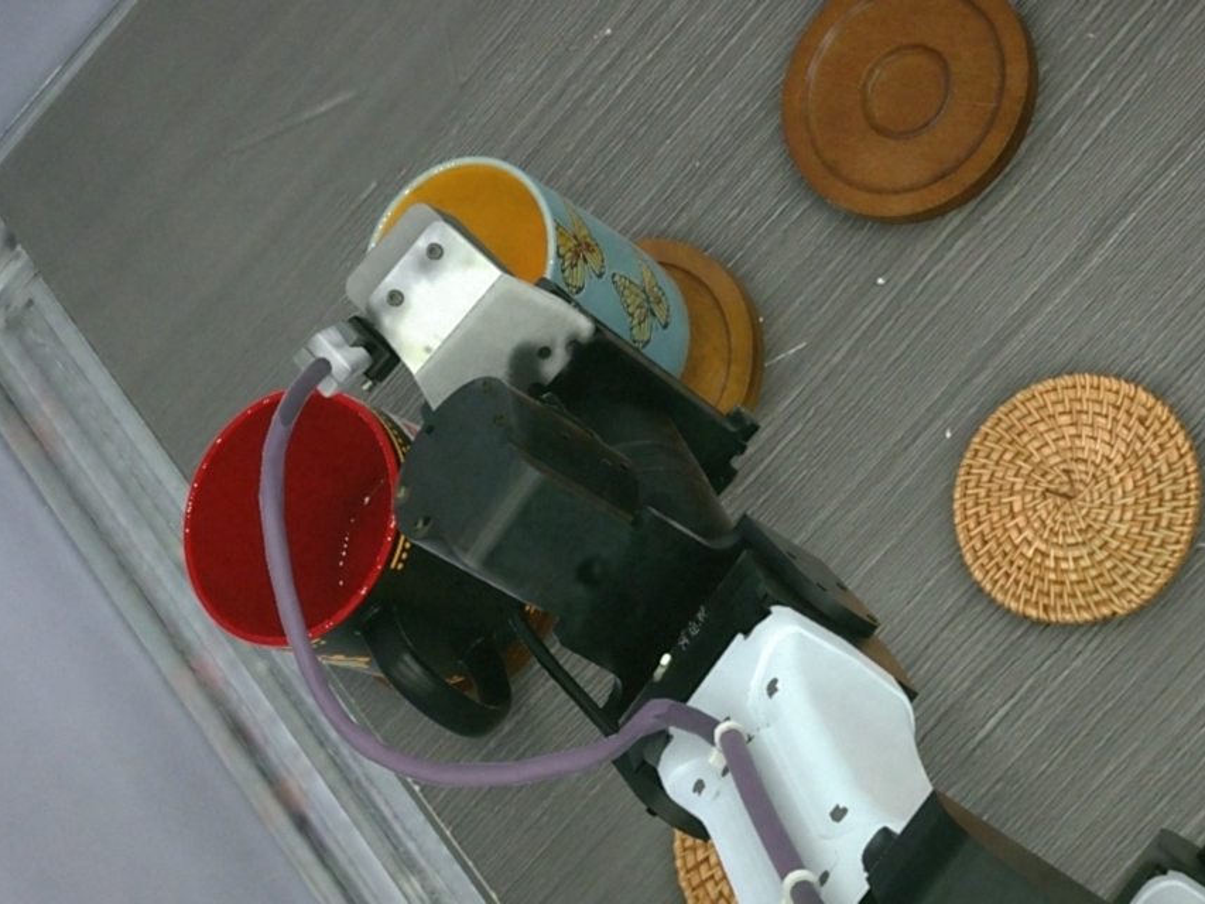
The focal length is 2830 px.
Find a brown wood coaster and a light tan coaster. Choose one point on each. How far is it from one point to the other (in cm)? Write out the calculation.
Brown wood coaster: at (909, 91), depth ≈ 115.5 cm
Light tan coaster: at (1116, 513), depth ≈ 106.9 cm
Gap in the image plane ≈ 18.5 cm
Depth gap = 115.5 − 106.9 = 8.6 cm
Total distance = √(gap in the image plane² + depth gap²) = √(18.5² + 8.6²) = 20.4 cm
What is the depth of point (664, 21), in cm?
122.8
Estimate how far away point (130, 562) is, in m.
1.38
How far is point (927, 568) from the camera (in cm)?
111.0
